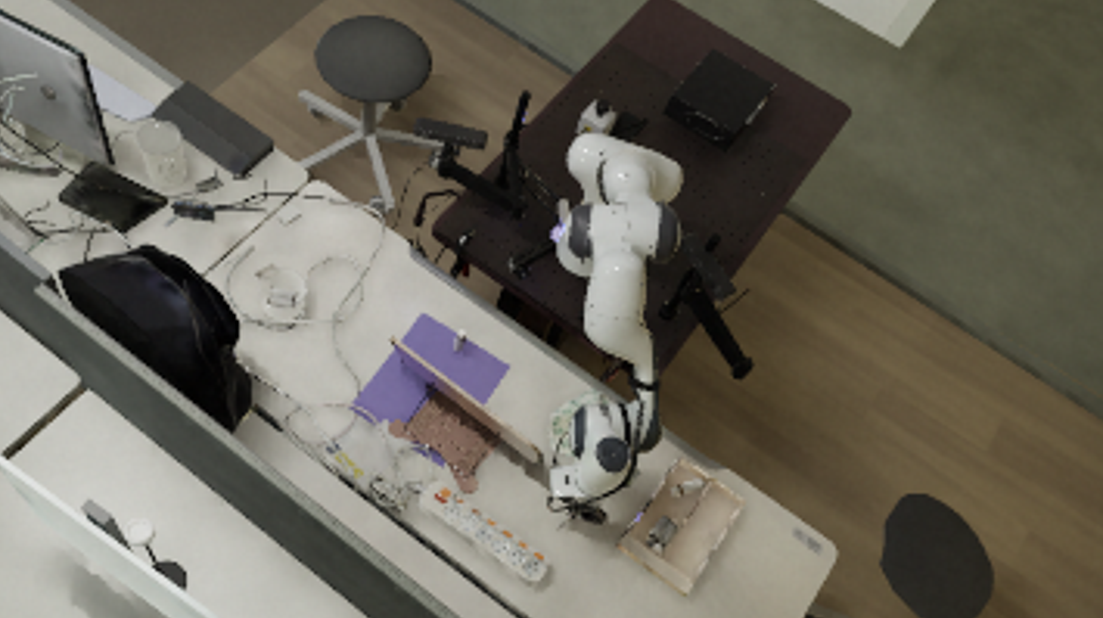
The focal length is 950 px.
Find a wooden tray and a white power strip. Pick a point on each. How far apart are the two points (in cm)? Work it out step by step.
Wooden tray: pixel (678, 557), depth ≈ 215.5 cm
White power strip: pixel (467, 513), depth ≈ 210.1 cm
Gap in the image plane ≈ 49.1 cm
Depth gap = 215.5 - 210.1 = 5.4 cm
Total distance = √(gap in the image plane² + depth gap²) = √(49.1² + 5.4²) = 49.4 cm
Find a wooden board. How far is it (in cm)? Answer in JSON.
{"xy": [467, 423], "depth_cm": 224.5}
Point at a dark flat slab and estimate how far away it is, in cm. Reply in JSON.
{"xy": [212, 135], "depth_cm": 248.7}
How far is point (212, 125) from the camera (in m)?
2.498
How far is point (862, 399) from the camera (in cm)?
324.2
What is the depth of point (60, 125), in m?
2.302
